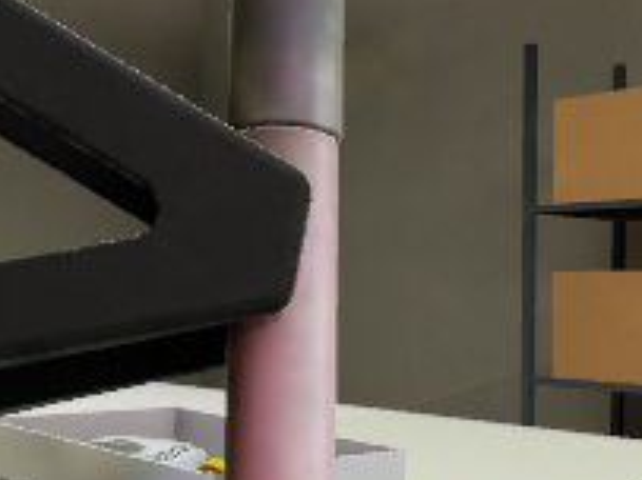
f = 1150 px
**Question:** Camera-to-surface at (330, 276) range? Use cm. Just the number.
**Answer:** 12.5

**Question:** How far off is the surface at (241, 187) from whoever took this picture? Use cm. Just the number.
**Answer:** 11.8

**Question:** What's the camera's distance to the surface at (333, 33)? Use cm. Just the number.
**Answer:** 12.9

**Question:** please estimate depth for the surface at (30, 456)
Use cm. Just the number.
**Answer:** 107.0

